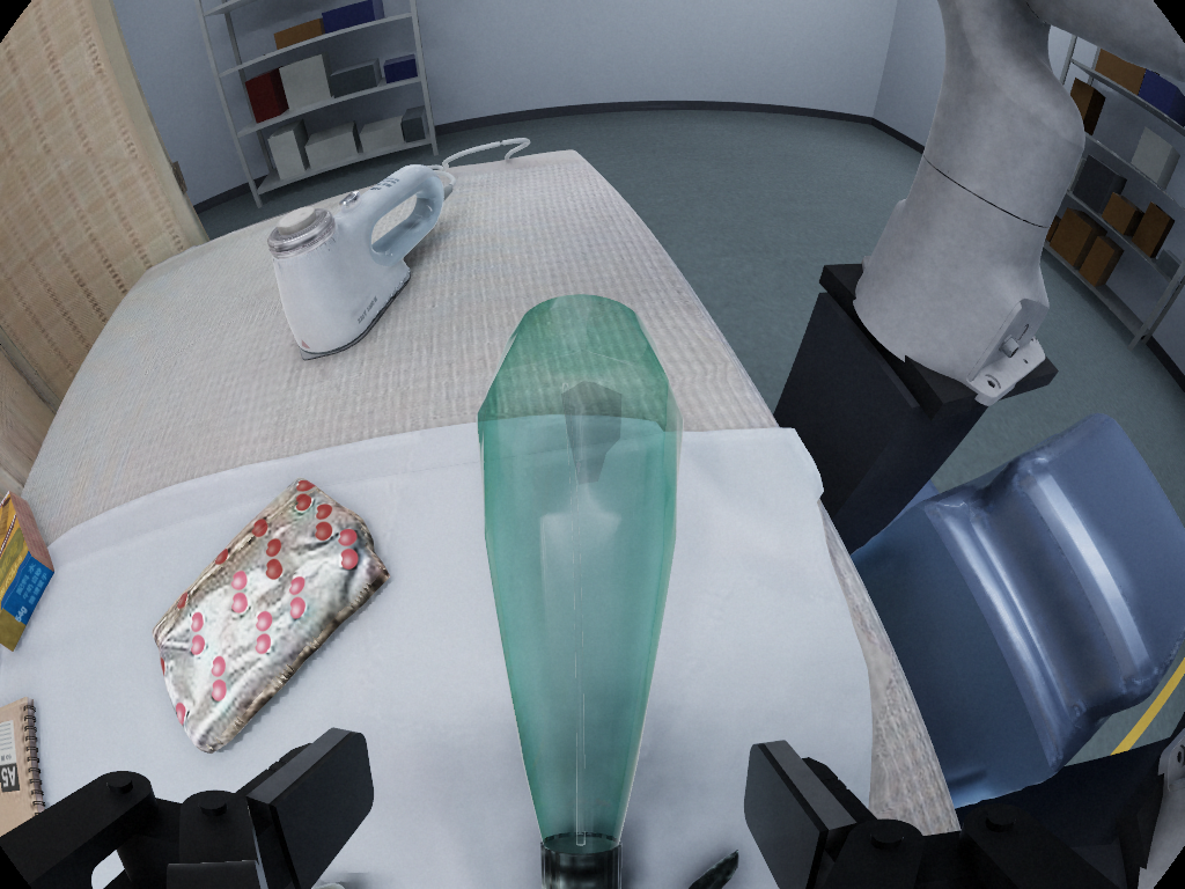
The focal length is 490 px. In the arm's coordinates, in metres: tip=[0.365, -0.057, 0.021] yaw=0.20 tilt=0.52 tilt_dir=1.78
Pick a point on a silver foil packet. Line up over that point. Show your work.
Silver foil packet: pixel (208, 674)
Spot straight below the gripper: (569, 770)
Offset right in the image ~ -0.188 m
Offset up in the image ~ 0.017 m
Image right, in the arm's axes = (cos(yaw), sin(yaw)) = (cos(0.20), sin(0.20)) = (0.980, 0.199)
Image up, in the arm's axes = (-sin(yaw), cos(yaw)) = (-0.199, 0.980)
Move = offset right * image right + offset up * image up = -0.188 * (0.980, 0.199) + 0.017 * (-0.199, 0.980) = (-0.188, -0.021) m
New position = tip + move = (0.365, -0.057) + (-0.188, -0.021) = (0.177, -0.078) m
Distance to move = sqrt((-0.188)**2 + (-0.021)**2) = 0.189 m
Lined up to begin with (within 0.02 m)? 0.189 >= 0.02, so no
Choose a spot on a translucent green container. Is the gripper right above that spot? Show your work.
Translucent green container: pixel (597, 384)
Spot straight below the gripper: (569, 770)
Offset right in the image ~ 0.010 m
Offset up in the image ~ 0.135 m
Image right, in the arm's axes = (cos(yaw), sin(yaw)) = (cos(0.20), sin(0.20)) = (0.980, 0.199)
Image up, in the arm's axes = (-sin(yaw), cos(yaw)) = (-0.199, 0.980)
Move = offset right * image right + offset up * image up = 0.010 * (0.980, 0.199) + 0.135 * (-0.199, 0.980) = (-0.017, 0.134) m
New position = tip + move = (0.365, -0.057) + (-0.017, 0.134) = (0.348, 0.077) m
Distance to move = sqrt((-0.017)**2 + 0.134**2) = 0.135 m
Lined up (within 0.02 m)? 0.135 >= 0.02, so no
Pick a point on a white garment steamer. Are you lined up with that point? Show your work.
White garment steamer: pixel (358, 281)
Spot straight below the gripper: (569, 770)
Offset right in the image ~ -0.174 m
Offset up in the image ~ 0.308 m
Image right, in the arm's axes = (cos(yaw), sin(yaw)) = (cos(0.20), sin(0.20)) = (0.980, 0.199)
Image up, in the arm's axes = (-sin(yaw), cos(yaw)) = (-0.199, 0.980)
Move = offset right * image right + offset up * image up = -0.174 * (0.980, 0.199) + 0.308 * (-0.199, 0.980) = (-0.232, 0.267) m
New position = tip + move = (0.365, -0.057) + (-0.232, 0.267) = (0.133, 0.210) m
Distance to move = sqrt((-0.232)**2 + 0.267**2) = 0.354 m
Lined up (within 0.02 m)? 0.354 >= 0.02, so no
